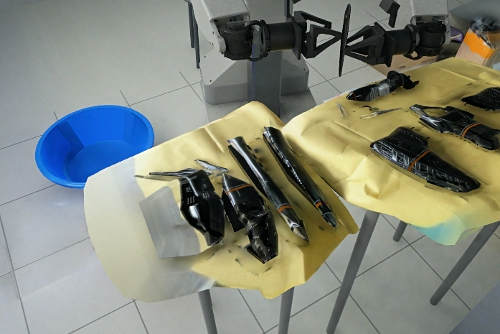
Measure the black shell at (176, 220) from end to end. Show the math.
Real span ≈ 16.7 cm
Edge pixels: (148, 231), (223, 202)
Span in the image = √((223 − 148)² + (231 − 202)²) = 80 px
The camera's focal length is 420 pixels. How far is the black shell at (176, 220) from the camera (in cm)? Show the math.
Depth = focal length × real span ÷ span in the image = 420 × 16.7 ÷ 80 = 87.7 cm
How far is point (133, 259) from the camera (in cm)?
88.7
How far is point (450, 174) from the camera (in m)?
0.823
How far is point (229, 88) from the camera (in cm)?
186.7
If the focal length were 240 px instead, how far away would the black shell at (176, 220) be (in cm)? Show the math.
Depth = focal length × real span ÷ span in the image = 240 × 16.7 ÷ 80 = 50.1 cm
